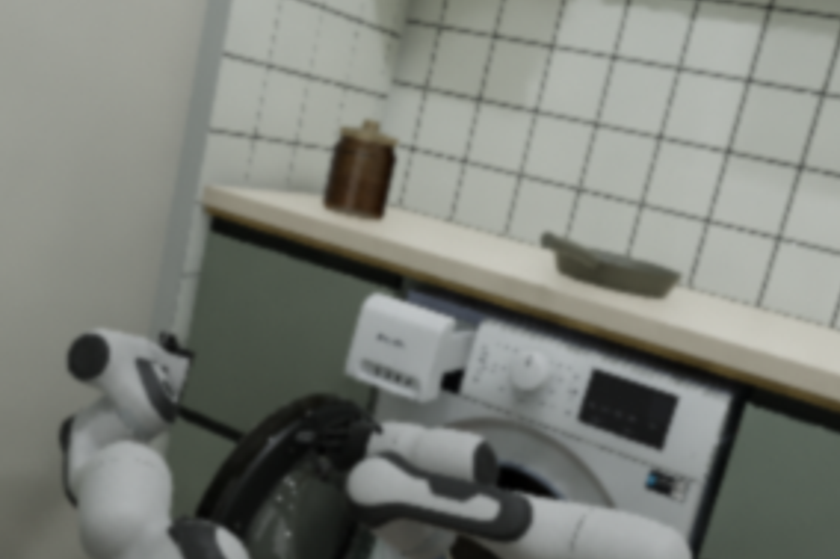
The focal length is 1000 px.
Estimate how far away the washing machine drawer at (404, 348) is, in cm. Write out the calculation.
True span: about 20.3 cm
Edge pixels: (355, 332), (463, 369)
Span in the image = sqrt((463 - 355)^2 + (369 - 332)^2) = 114 px
Depth = focal length * true span / span in the image = 1000 * 20.3 / 114 = 178.1 cm
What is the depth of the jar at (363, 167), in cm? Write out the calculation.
True span: about 12.8 cm
Edge pixels: (331, 161), (393, 174)
Span in the image = sqrt((393 - 331)^2 + (174 - 161)^2) = 63 px
Depth = focal length * true span / span in the image = 1000 * 12.8 / 63 = 203.2 cm
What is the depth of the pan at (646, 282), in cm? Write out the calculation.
True span: about 22.8 cm
Edge pixels: (553, 253), (673, 289)
Span in the image = sqrt((673 - 553)^2 + (289 - 253)^2) = 125 px
Depth = focal length * true span / span in the image = 1000 * 22.8 / 125 = 182.4 cm
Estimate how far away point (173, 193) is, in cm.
200.3
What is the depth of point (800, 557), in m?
1.496
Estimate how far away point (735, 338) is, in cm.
154.5
